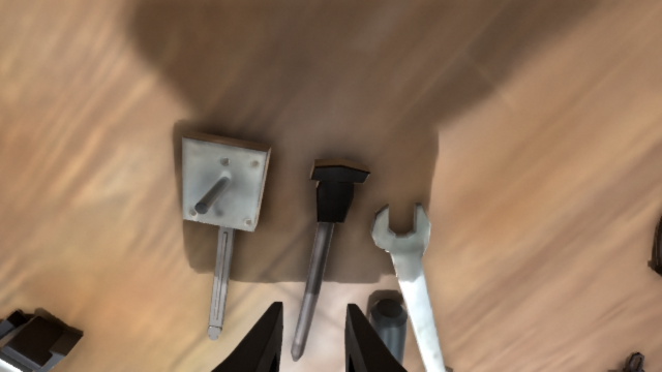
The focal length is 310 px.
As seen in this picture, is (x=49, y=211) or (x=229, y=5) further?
(x=49, y=211)

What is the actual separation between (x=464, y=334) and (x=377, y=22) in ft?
0.51

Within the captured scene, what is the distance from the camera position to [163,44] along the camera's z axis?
0.11 meters

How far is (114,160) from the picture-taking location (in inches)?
4.95

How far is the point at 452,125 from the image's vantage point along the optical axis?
0.13 m

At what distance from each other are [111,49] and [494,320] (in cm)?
20.8

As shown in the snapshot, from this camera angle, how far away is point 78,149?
0.12m

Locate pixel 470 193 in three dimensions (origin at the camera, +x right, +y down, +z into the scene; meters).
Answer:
(0.061, 0.003, 0.137)

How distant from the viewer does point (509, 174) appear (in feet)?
0.44

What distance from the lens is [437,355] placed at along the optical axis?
16.4cm

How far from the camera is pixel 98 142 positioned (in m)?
0.12

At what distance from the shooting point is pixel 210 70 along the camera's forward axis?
116 mm

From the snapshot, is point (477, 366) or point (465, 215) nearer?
point (465, 215)

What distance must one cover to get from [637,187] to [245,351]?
17.3 cm

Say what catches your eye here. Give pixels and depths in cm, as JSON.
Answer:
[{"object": "open end wrench", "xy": [409, 275], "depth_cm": 14.6}]

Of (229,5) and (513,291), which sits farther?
(513,291)

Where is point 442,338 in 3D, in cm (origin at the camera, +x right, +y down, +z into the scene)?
(5.8, 8.0, 16.5)

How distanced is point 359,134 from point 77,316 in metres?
0.16
